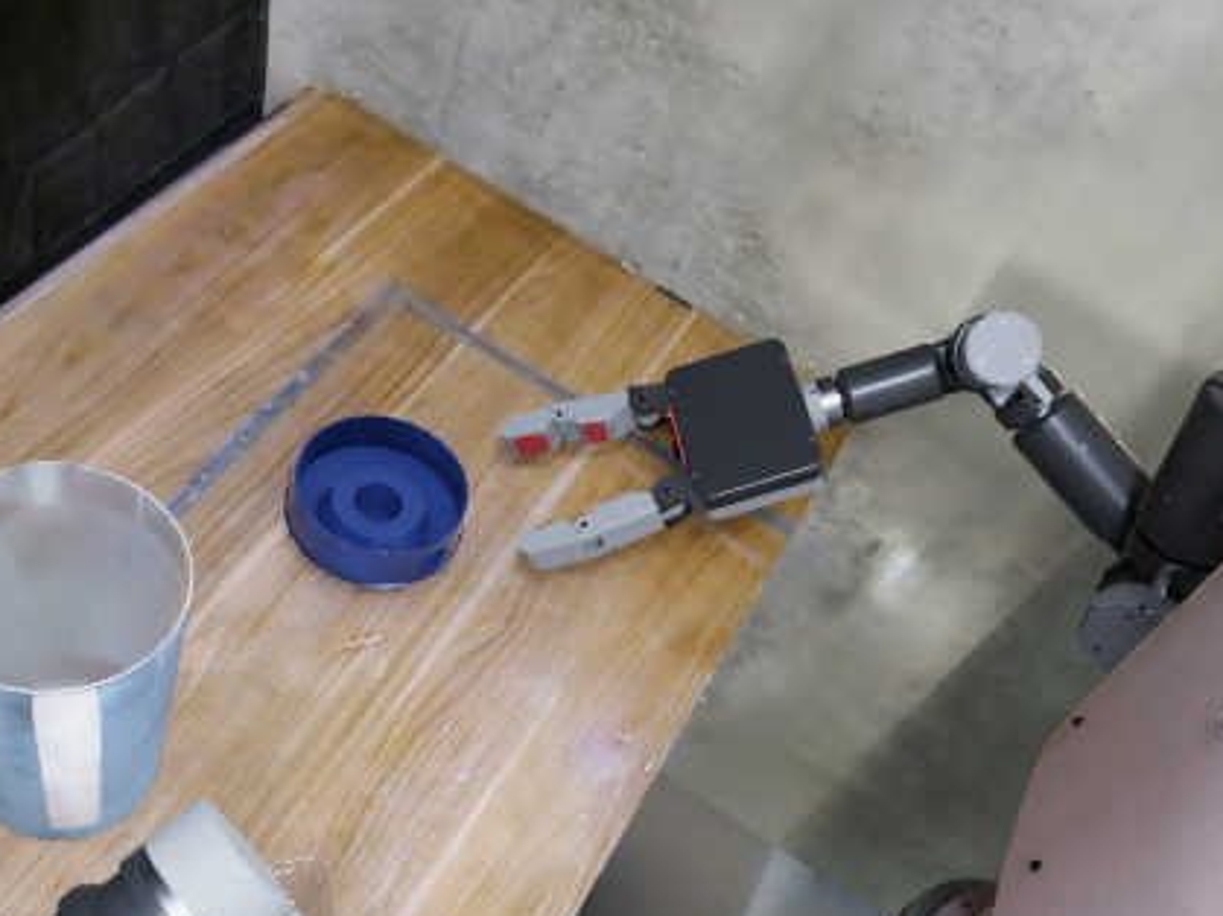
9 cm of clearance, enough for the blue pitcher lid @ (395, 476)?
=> No
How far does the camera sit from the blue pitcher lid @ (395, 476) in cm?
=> Around 118.3 cm
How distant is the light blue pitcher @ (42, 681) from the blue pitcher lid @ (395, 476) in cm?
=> Around 34.4 cm
